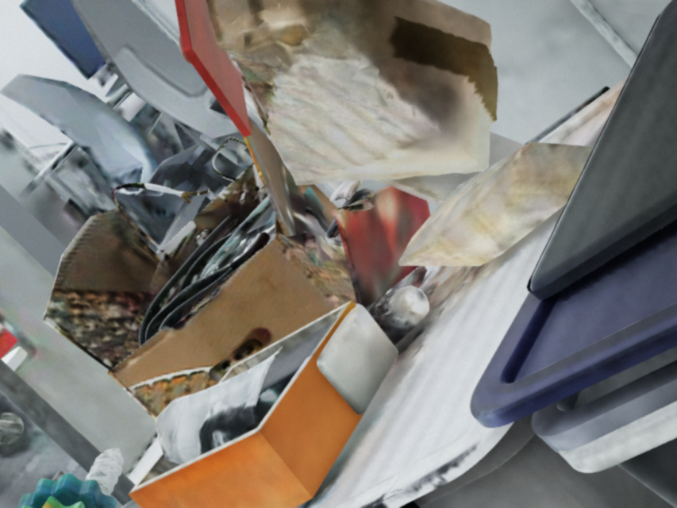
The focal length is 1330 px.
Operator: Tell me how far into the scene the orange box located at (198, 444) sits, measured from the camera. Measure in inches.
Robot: About 32.7 inches.
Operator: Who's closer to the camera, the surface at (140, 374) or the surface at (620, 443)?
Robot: The surface at (620, 443).
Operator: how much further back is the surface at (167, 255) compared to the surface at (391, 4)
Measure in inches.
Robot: About 52.9 inches.
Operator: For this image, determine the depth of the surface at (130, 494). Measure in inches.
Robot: About 32.4 inches.
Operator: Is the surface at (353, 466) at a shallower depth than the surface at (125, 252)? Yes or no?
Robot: Yes.
